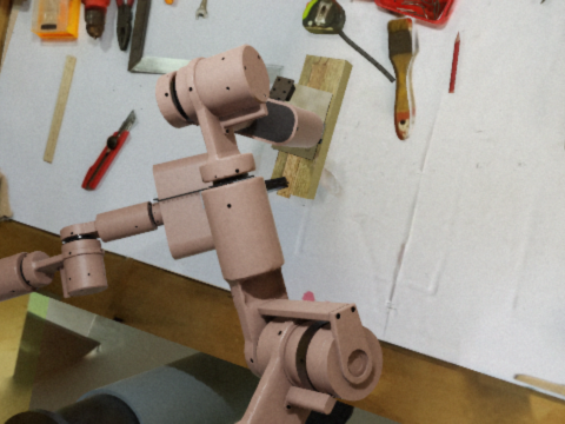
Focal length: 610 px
Input: depth from camera for the light brown wooden block located at (x=336, y=72)
Output: 92.6 centimeters
Input: Estimate the camera's range to the red utility knife located at (x=111, y=154).
Output: 111.6 centimeters
Input: Range to the red electric drill located at (x=94, y=11)?
Output: 110.0 centimeters
Input: Estimate depth: the point at (x=241, y=80).
Output: 57.2 centimeters
